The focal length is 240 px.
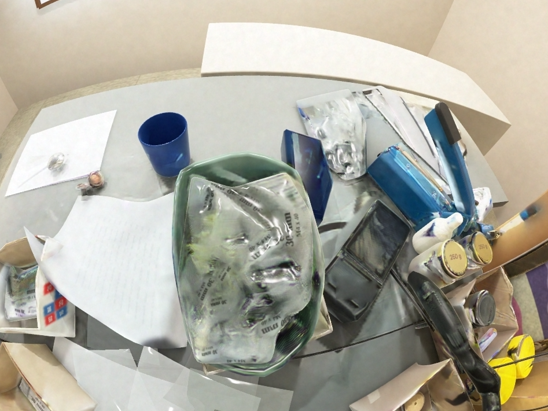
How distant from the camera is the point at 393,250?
1.165ft

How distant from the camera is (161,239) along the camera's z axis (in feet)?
1.073

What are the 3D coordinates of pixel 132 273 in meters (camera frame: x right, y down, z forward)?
(-0.193, 0.093, 0.288)

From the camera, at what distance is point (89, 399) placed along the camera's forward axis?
0.619 ft

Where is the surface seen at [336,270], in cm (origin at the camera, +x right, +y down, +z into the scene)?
(8.2, 8.4, 30.7)

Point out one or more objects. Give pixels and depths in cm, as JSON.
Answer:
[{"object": "black rectangular case", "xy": [359, 258], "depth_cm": 33.3}, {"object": "white sheet", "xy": [89, 139], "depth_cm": 43.2}, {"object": "blue heat sealer", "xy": [389, 171], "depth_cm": 42.0}, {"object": "carton", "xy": [70, 404], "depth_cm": 15.0}]

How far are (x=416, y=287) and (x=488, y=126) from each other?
1.209 metres

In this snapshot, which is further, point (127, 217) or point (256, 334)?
point (127, 217)

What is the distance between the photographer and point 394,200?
0.432 metres

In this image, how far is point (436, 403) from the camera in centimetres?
23.2

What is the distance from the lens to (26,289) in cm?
21.2

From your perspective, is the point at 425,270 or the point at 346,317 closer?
the point at 346,317

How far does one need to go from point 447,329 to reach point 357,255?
16.9cm

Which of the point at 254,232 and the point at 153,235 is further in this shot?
the point at 153,235

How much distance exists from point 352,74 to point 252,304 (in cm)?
74.7

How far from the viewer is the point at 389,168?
0.417 meters

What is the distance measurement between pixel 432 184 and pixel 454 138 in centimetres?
10.5

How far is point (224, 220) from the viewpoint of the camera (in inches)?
8.67
